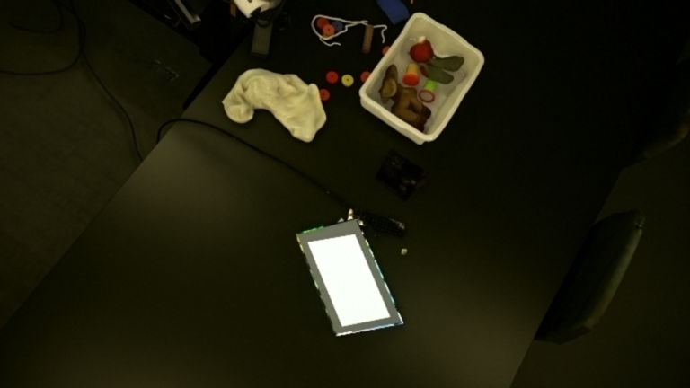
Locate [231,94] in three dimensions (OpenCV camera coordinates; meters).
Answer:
(-0.329, -0.287, 1.731)

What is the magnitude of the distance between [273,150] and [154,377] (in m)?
0.690

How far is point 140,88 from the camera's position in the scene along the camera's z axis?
8.138 ft

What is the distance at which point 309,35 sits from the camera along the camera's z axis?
1.863 m

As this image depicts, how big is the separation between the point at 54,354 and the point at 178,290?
0.331 meters

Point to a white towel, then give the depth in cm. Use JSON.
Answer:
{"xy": [269, 93], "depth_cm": 173.1}

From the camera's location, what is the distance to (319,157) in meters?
1.759

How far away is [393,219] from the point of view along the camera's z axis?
1.748 metres

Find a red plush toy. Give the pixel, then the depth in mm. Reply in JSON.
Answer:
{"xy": [420, 55], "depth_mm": 1837}

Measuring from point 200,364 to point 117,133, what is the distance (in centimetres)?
123.0

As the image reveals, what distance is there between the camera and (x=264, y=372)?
1569 millimetres

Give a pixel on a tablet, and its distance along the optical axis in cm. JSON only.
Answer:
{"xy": [337, 266], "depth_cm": 161.2}

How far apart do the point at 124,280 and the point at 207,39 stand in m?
1.094

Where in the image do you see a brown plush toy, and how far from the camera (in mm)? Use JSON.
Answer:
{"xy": [418, 117], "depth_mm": 1804}

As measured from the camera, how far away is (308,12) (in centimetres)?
188.5

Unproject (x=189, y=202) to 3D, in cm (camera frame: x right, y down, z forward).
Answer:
(-43.1, 2.4, 165.5)

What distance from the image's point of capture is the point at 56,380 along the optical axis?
1477 mm

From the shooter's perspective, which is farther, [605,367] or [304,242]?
[605,367]

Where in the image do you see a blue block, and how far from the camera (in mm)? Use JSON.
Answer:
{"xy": [399, 13], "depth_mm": 1924}

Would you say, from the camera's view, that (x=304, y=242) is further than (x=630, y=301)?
No

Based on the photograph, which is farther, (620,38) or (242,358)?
(620,38)

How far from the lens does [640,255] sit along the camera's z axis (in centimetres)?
268.4
